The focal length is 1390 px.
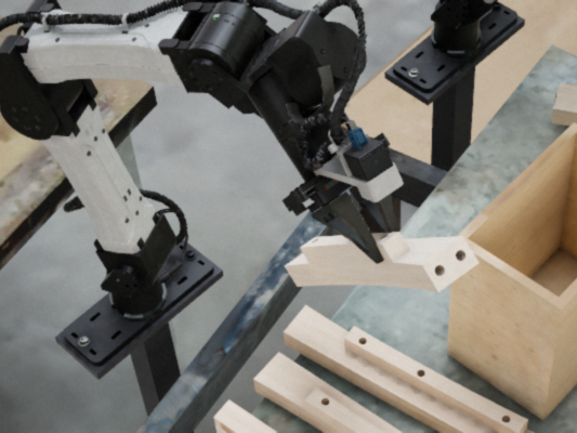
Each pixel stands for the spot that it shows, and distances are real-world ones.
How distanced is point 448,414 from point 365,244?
1.188 feet

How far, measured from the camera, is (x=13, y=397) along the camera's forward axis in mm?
2556

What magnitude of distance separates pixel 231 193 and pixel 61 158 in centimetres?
133.9

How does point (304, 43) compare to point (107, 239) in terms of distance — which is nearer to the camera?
point (304, 43)

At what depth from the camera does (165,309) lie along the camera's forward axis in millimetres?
1705

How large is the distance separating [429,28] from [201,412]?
1.455 metres

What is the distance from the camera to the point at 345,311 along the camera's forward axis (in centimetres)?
170.5

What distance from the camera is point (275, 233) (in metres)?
2.759

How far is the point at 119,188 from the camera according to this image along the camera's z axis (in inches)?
60.35

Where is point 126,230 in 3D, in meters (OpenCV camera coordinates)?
(-0.183, 0.015, 1.558)

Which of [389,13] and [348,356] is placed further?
[389,13]

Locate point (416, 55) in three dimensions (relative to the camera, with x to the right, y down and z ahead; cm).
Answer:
(17.9, -22.5, 194.7)

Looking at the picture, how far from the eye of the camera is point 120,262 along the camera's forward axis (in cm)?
159.8

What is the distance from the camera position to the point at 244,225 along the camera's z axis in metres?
2.775

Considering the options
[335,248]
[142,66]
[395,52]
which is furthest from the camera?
[395,52]

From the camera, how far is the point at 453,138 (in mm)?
2079

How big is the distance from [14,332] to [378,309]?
3.746 feet

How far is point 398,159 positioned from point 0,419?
3.379 ft

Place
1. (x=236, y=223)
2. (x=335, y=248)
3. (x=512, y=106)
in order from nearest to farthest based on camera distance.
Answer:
(x=335, y=248) < (x=512, y=106) < (x=236, y=223)

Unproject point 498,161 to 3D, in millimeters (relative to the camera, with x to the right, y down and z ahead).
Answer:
(278, -72, 1839)

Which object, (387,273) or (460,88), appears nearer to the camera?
(387,273)

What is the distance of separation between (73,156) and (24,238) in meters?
0.465

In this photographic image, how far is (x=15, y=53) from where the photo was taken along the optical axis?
1.357 meters
